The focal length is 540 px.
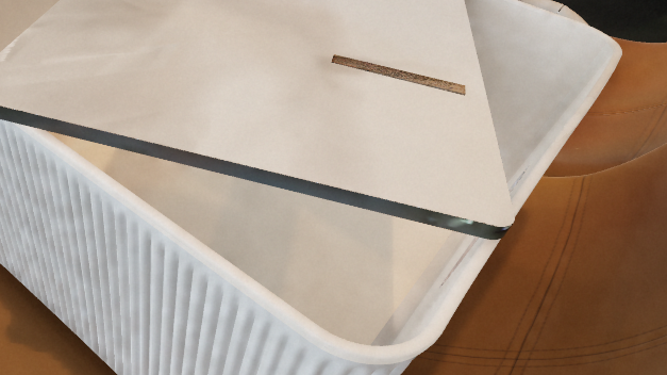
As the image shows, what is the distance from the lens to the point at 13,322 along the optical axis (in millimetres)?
275

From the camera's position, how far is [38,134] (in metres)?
0.173

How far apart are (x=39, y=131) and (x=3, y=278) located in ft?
0.559

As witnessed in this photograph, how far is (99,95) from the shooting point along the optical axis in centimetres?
18.7

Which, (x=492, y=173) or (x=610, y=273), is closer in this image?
(x=492, y=173)

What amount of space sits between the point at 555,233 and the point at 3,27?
1.412 ft

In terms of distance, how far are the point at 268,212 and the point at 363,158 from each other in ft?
0.661

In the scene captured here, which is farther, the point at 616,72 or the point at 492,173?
the point at 616,72

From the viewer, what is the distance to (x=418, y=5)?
0.310 meters

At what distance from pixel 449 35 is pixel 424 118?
0.082 metres

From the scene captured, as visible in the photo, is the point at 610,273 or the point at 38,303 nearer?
the point at 38,303

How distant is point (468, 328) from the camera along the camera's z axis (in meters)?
0.354

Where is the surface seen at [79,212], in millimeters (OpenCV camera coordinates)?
(-97, 10, 191)

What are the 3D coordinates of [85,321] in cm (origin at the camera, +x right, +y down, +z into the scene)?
(-12.4, 6.8, 25.2)

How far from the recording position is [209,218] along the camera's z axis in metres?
0.367

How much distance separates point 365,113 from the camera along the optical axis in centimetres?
21.9

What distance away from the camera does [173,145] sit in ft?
0.581

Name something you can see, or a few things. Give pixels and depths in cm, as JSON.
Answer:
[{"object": "white board lid", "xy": [385, 49], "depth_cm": 26.3}]
